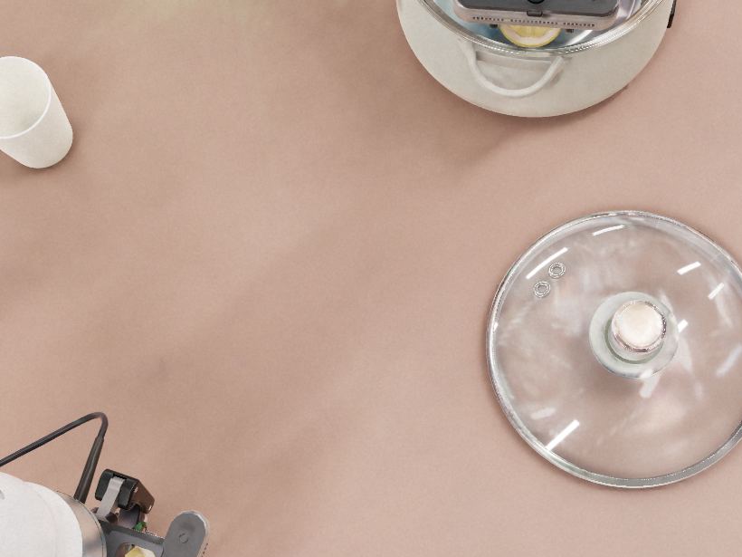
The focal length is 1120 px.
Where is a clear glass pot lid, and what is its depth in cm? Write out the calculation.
Pixel: (661, 369)
Endpoints: (527, 247), (730, 450)
Size in pixels = √((730 − 527)² + (450 − 247)²) = 287 px
Real size ≈ 24.0 cm
Distance = focal length × real size ÷ size in pixels = 1120 × 24.0 ÷ 287 = 93.7 cm
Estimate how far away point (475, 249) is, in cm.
98.2
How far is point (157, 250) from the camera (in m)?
0.985
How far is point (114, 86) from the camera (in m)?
1.028
